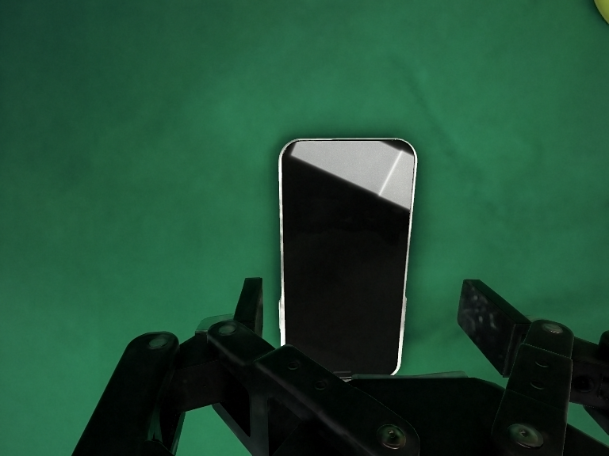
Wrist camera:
The camera is separated from point (323, 281) by 207 millimetres.
Of the black smartphone at pixel (354, 212) and point (571, 335), the one in front from the camera's view is point (571, 335).
Point (155, 108) sits 186 millimetres from the camera.
In this image, the depth of point (434, 173) is roughly 203 millimetres.
From where the picture was taken, point (174, 241) is about 206 millimetres away.
The depth of point (381, 350) exceeds that of point (503, 442) by 155 millimetres.
The 3D distance between point (571, 335) and the black smartphone at pixel (354, 212) comes to 109 millimetres.
A string stretched from point (323, 281) to point (381, 350) would measure 59 millimetres.
